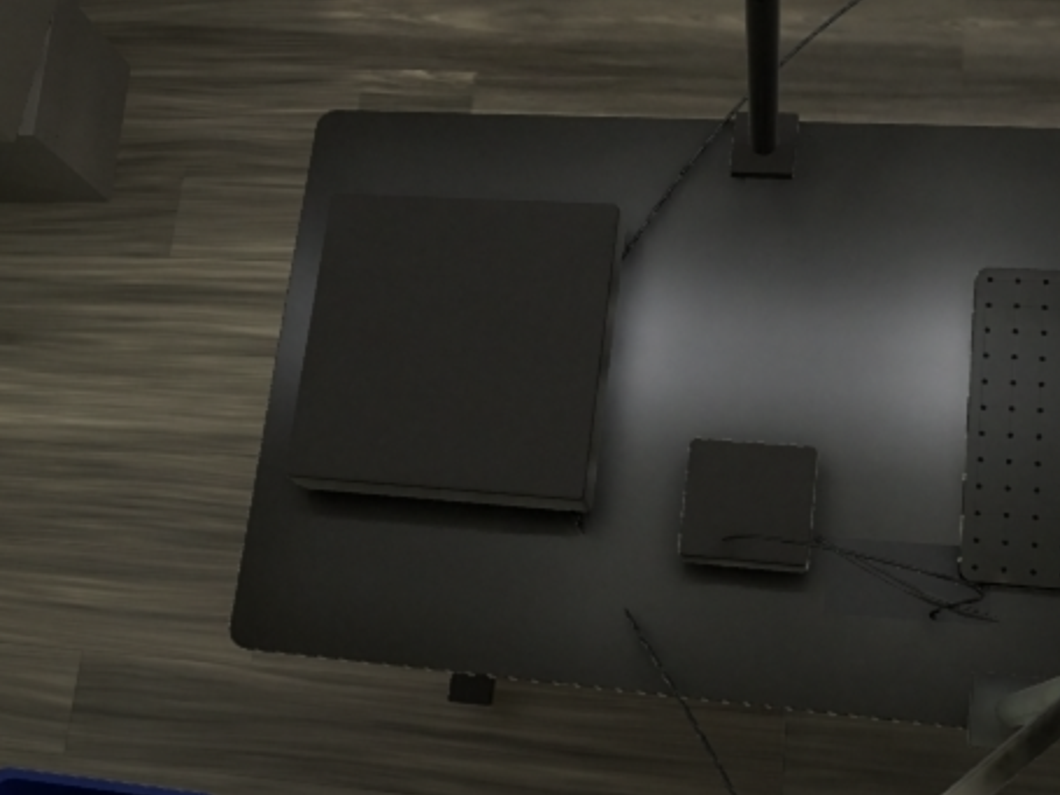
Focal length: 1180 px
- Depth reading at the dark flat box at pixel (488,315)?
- 114.6 centimetres.
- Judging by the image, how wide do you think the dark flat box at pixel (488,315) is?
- 30.5 centimetres.
